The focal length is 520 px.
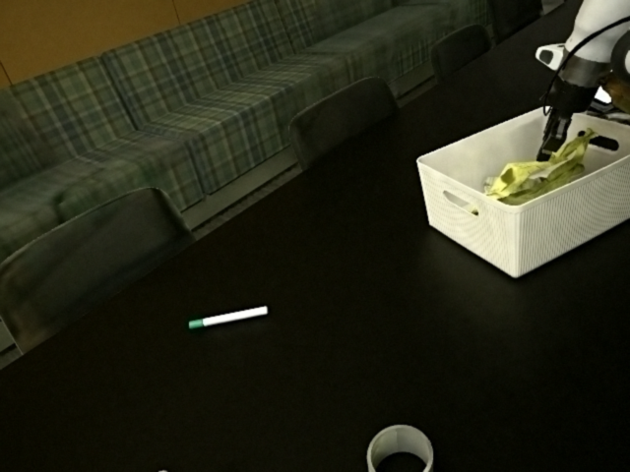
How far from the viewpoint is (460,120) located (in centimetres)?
163.7

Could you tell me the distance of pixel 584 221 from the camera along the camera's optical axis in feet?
3.238

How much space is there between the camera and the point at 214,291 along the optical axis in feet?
3.679

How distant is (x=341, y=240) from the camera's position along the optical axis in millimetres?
1197

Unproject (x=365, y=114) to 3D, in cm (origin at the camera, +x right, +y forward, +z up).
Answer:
(17.0, 175.3, 40.8)

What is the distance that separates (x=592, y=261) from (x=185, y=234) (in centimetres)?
104.3

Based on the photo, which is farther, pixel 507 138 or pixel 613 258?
pixel 507 138

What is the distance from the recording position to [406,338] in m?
0.906

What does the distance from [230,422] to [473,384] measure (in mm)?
383

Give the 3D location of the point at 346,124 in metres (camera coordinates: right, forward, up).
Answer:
(0.102, 1.713, 0.366)

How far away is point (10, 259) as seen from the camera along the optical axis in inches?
49.13

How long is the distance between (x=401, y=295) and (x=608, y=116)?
0.926 meters

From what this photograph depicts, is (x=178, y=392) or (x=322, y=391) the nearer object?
(x=322, y=391)

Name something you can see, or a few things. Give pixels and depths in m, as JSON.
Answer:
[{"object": "yellow cloth", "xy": [510, 175], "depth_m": 1.067}, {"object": "marker", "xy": [254, 313], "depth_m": 1.018}, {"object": "large tape roll", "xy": [384, 444], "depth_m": 0.711}]

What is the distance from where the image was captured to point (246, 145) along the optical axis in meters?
2.841

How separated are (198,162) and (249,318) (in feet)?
5.789

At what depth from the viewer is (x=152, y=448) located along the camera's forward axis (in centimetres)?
80.9

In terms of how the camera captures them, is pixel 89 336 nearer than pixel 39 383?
No
